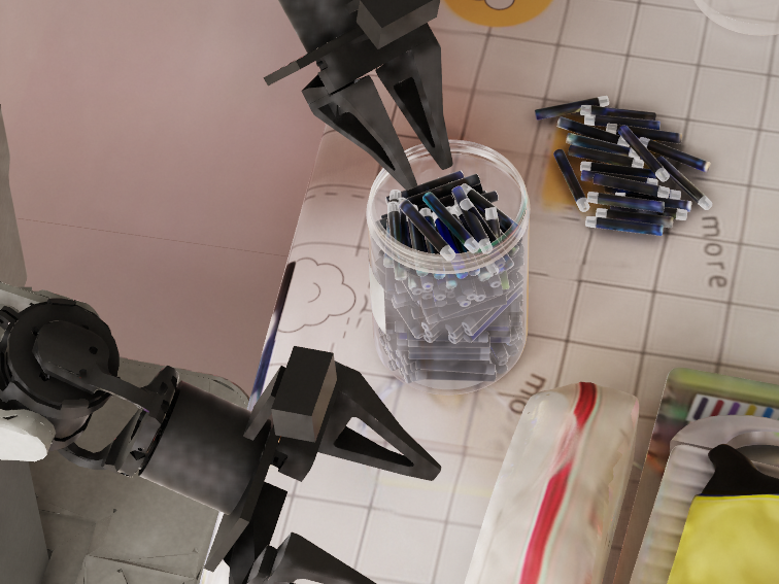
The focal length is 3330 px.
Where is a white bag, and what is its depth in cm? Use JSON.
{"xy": [535, 503], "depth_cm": 196.6}
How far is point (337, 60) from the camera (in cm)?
196.8
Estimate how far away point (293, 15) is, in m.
1.992
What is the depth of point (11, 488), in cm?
247.1
